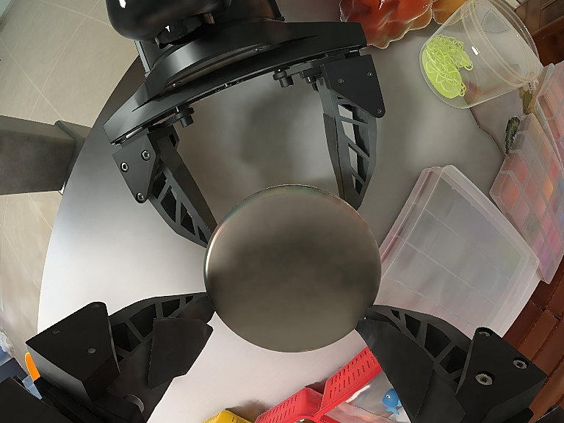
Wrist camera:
Does the red basket at [368, 376] appear closer to the camera than pixel [142, 120] in this picture? Write 1 for yes and 0 for no.
Answer: 0
Does the clear plastic jar at [463, 78] appear closer to the camera than pixel [350, 214] in this picture? Write 1 for yes and 0 for no.
Answer: 0
Does pixel [193, 187] appear closer to the camera than pixel [215, 315] in this picture? Write 1 for yes and 0 for no.
Answer: 1
Does pixel [160, 103] appear closer to the camera than pixel [161, 313] in this picture? Write 1 for yes and 0 for no.
Answer: 0
How far is pixel [236, 391] from me, looking through this camera? Tell me briefly.
Answer: Its depth is about 23.5 cm.
Could you work out the distance between the clear plastic jar at [463, 78] and the red basket at [368, 376]? Tell me briefly.
Answer: About 25.9 cm apart.
What's the straight distance from pixel [236, 391] over to pixel [350, 214]? Tell me briefly.
Answer: Close to 27.0 cm.
